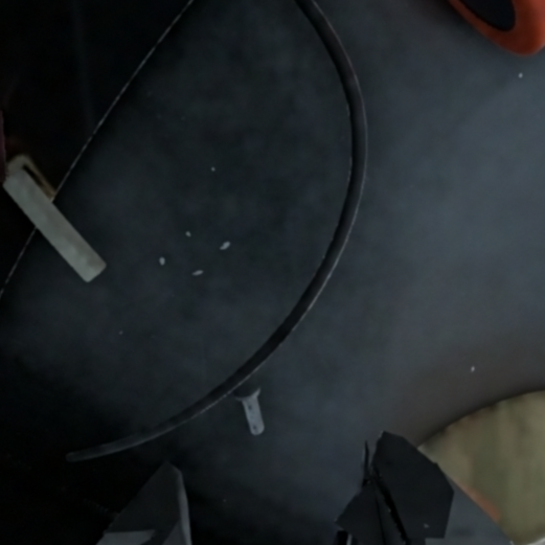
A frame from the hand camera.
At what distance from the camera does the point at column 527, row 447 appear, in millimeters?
about 117 millimeters
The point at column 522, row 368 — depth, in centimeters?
about 12.8 centimeters
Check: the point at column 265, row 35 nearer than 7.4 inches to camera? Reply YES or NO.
YES
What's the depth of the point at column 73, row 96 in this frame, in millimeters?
about 79 millimeters
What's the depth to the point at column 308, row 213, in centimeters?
about 10.2 centimeters
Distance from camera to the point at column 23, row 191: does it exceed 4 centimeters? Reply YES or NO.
YES
